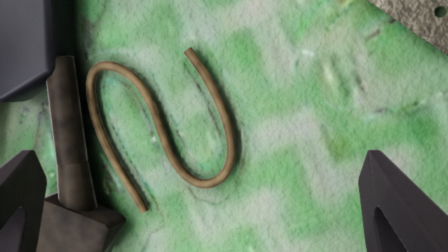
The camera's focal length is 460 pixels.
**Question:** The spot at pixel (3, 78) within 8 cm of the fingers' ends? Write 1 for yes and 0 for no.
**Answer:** 0

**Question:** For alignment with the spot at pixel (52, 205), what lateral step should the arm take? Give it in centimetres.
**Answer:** Centering the tool tip on the spot at pixel (52, 205) calls for a sideways translation of 8.8 cm left.

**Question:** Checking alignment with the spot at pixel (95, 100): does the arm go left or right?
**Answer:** The lateral correction needed for the spot at pixel (95, 100) is to the left.

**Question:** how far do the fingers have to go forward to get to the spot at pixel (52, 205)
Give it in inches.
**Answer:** The fingertips would draw level with the spot at pixel (52, 205) after a forward move of 2.5 in.

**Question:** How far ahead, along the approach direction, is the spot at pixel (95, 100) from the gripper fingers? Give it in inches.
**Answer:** Counting only the direction the gripper points, the spot at pixel (95, 100) is ahead of the jaw tips by 4.4 in.

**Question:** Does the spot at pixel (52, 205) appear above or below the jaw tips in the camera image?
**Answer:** The spot at pixel (52, 205) appears below the jaw tips in the camera image.

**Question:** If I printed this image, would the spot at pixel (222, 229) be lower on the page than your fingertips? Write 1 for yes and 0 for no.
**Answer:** 1.

